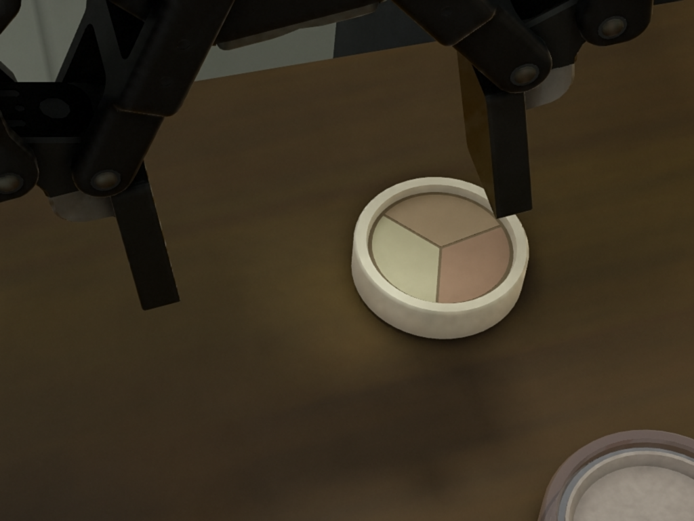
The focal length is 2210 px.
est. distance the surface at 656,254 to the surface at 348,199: 9.0 cm
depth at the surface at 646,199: 65.1 cm
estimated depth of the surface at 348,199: 64.3 cm
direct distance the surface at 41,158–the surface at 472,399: 21.5 cm
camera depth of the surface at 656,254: 63.9 cm
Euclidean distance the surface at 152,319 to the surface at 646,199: 15.2 cm
